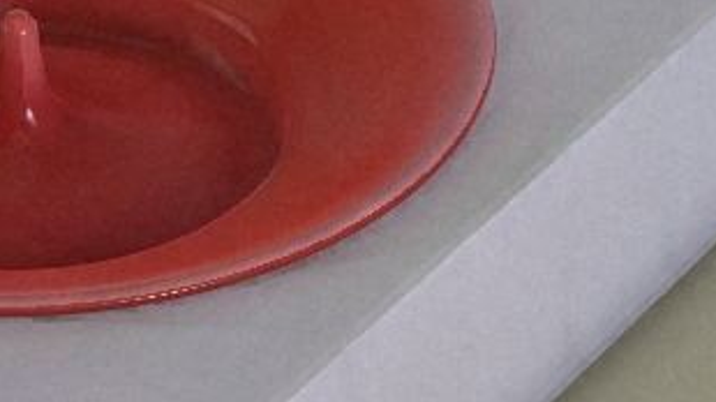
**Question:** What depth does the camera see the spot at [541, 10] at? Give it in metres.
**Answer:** The camera is 0.526 m from the spot at [541, 10].

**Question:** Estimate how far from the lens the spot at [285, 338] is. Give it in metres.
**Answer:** 0.476 m from the camera.

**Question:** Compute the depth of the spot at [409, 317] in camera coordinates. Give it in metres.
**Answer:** I'd say 0.484 m.

